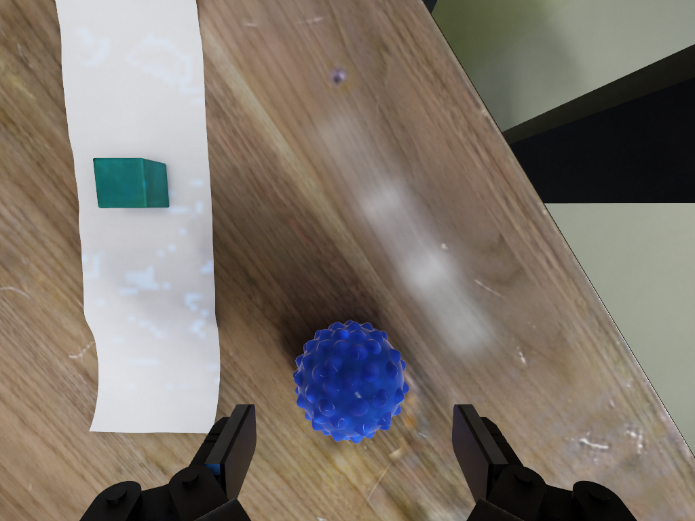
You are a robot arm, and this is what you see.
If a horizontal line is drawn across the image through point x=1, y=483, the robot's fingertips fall above it.
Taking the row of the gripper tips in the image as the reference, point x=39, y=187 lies above it.
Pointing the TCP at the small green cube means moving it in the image up.
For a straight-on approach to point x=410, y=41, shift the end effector 33 millimetres right and 184 millimetres up.
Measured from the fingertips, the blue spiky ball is 17 millimetres away.
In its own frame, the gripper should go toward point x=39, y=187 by 189 millimetres left and 103 millimetres up.
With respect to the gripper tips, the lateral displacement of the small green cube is 120 millimetres left.
